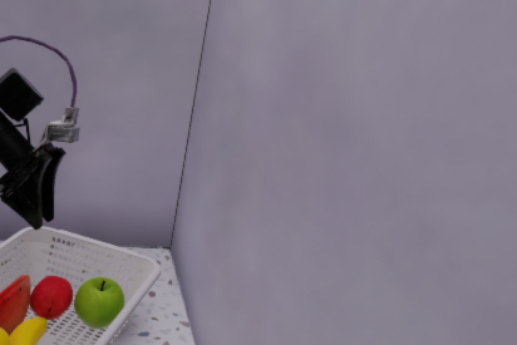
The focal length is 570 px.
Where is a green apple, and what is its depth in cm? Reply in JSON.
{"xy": [98, 292], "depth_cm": 90.9}
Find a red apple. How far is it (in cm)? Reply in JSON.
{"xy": [43, 302], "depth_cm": 90.8}
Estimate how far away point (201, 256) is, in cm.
102.5
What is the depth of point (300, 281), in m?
0.584
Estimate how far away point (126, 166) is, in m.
1.231
